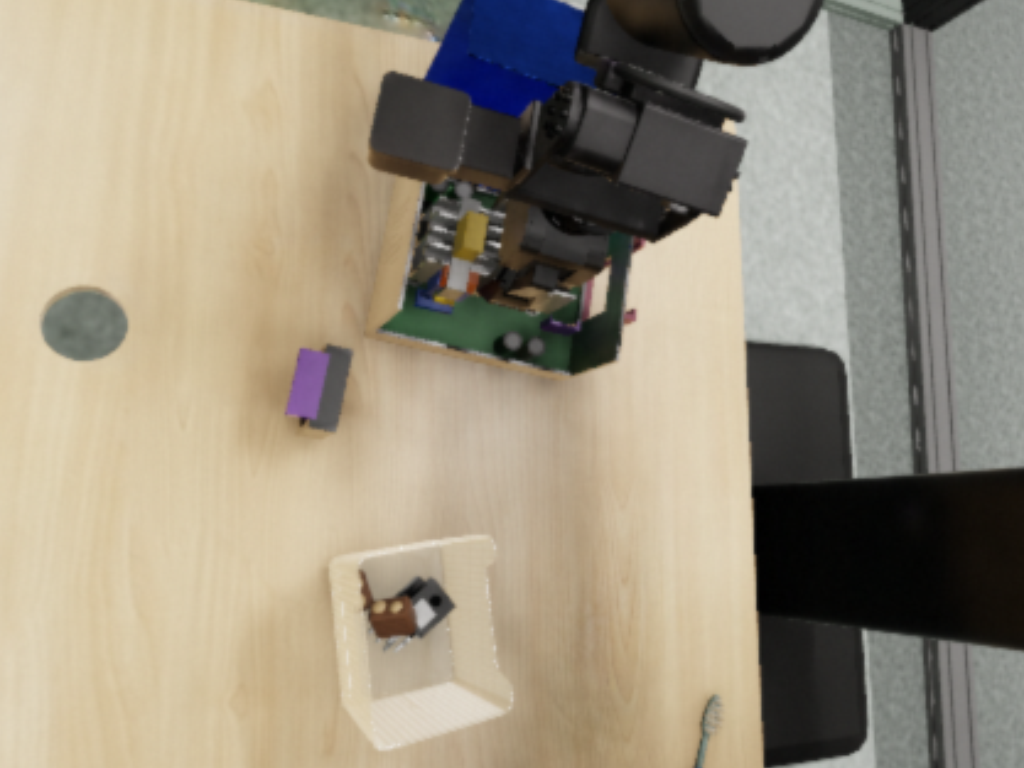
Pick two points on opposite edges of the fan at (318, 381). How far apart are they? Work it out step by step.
Physical span: about 6.2 cm
Opposite edges: (307, 436), (327, 343)
Span in the image = sqrt((327 - 307)^2 + (436 - 343)^2) = 95 px
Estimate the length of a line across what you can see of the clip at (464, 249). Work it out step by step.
Physical span: about 7.4 cm
Opposite edges: (449, 304), (478, 201)
Span in the image = sqrt((478 - 449)^2 + (304 - 201)^2) = 107 px
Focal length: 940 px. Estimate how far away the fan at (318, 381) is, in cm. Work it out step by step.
Depth = focal length * physical span / span in the image = 940 * 6.2 / 95 = 61.3 cm
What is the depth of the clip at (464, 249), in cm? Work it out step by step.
Depth = focal length * physical span / span in the image = 940 * 7.4 / 107 = 65.0 cm
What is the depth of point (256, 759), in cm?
60.3
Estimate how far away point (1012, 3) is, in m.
2.065
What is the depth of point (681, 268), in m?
0.822
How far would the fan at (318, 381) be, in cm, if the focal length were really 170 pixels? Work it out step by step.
Depth = focal length * physical span / span in the image = 170 * 6.2 / 95 = 11.1 cm
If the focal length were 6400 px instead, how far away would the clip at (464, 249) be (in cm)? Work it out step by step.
Depth = focal length * physical span / span in the image = 6400 * 7.4 / 107 = 442.6 cm
